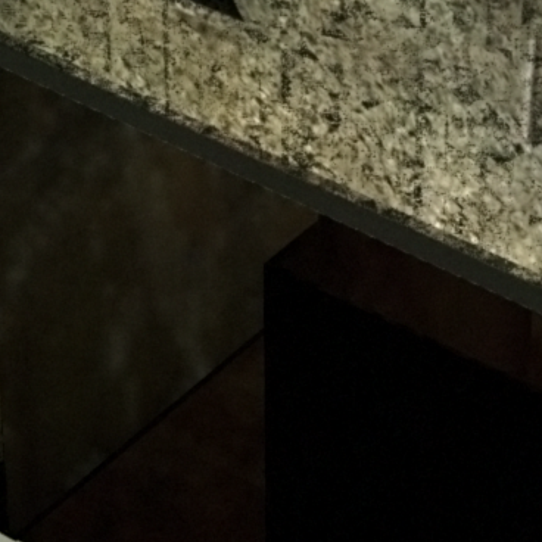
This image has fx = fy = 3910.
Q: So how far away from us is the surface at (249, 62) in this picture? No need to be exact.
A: about 461 cm
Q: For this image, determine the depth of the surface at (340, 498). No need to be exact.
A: about 489 cm
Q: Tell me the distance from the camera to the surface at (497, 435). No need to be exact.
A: about 464 cm
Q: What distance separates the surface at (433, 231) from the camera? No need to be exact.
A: about 455 cm
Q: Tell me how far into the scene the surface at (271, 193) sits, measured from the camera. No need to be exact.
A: about 563 cm
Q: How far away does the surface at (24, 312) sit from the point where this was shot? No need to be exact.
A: about 522 cm
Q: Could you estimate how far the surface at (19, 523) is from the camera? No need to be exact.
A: about 541 cm
